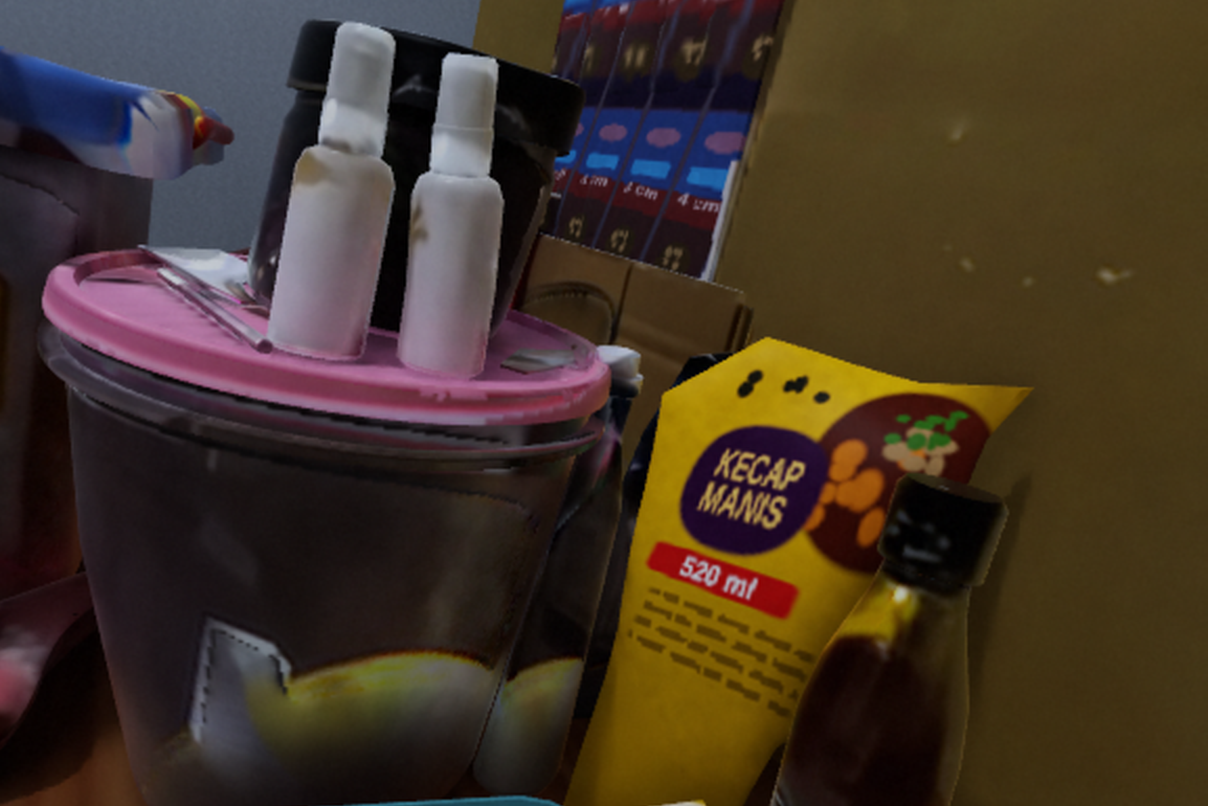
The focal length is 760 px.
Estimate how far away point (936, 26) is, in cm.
35.9
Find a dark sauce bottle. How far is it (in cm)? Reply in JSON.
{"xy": [876, 767], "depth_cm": 23.2}
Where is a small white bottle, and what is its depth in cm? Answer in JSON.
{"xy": [449, 279], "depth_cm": 25.4}
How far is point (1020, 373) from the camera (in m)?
0.314
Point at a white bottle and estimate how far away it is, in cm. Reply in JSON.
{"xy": [356, 99], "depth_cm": 23.5}
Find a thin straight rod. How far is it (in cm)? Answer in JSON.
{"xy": [195, 296], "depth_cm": 28.2}
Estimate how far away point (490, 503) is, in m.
0.264
